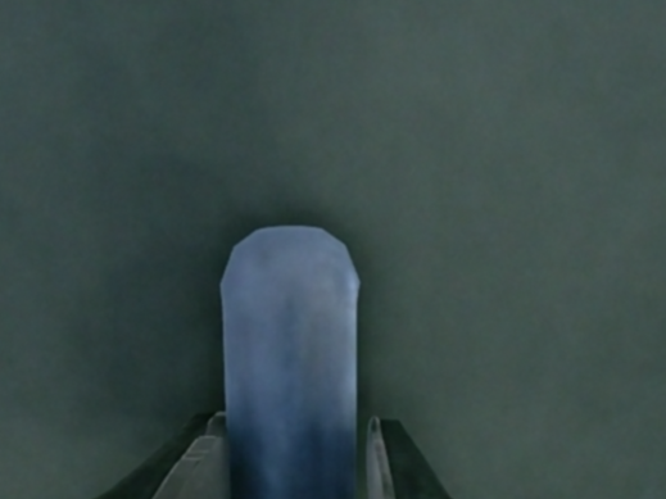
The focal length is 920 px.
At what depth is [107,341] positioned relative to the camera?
0.161 m

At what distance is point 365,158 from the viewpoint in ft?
0.504

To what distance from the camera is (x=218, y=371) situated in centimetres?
16.2

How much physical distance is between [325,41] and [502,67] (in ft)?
0.096

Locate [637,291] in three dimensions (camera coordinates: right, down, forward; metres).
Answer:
(0.052, 0.007, 0.157)

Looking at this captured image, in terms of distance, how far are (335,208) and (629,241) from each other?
0.050 meters

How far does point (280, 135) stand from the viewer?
0.153m

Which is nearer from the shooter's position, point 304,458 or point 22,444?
point 304,458

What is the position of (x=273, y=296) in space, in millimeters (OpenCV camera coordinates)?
(-8, 7, 127)

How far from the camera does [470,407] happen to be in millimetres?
162

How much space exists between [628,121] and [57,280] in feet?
0.329

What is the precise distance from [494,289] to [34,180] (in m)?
0.080

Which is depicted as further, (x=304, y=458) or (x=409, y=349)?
(x=409, y=349)

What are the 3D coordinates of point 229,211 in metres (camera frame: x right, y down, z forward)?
(-0.018, -0.007, 0.156)

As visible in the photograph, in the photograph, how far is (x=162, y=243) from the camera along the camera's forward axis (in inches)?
6.20

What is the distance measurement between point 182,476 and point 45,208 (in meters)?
0.065

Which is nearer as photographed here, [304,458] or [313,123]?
[304,458]

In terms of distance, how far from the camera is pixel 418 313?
0.159m

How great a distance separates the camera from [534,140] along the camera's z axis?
0.152 m

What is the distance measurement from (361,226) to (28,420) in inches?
2.70

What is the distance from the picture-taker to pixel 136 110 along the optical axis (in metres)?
0.153
